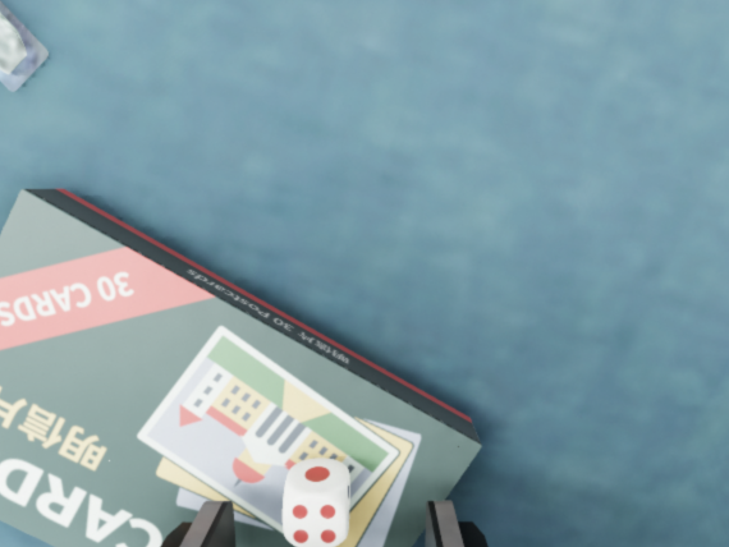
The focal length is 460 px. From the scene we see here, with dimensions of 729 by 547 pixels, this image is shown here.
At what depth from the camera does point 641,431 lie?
0.497 feet

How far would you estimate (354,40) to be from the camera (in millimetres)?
130

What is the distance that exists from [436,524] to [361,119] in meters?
0.112

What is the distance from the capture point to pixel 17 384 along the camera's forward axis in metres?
0.134

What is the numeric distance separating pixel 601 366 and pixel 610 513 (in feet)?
0.175

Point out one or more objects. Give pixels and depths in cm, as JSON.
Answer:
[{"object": "white die", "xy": [311, 487], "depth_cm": 12.2}]

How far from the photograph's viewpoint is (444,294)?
0.472 ft

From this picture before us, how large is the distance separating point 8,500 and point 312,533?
94mm

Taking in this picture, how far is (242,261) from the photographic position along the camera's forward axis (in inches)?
5.63

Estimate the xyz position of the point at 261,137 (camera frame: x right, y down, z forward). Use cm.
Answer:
(-3.0, -4.0, 13.6)

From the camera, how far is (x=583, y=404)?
0.492ft

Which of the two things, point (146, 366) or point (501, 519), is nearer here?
point (146, 366)

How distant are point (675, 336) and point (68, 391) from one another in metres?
0.184

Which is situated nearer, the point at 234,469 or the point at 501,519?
the point at 234,469

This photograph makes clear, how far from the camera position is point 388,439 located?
135 millimetres

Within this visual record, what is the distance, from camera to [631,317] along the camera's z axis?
144 mm

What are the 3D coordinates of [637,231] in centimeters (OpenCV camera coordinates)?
(8.3, -1.3, 13.9)
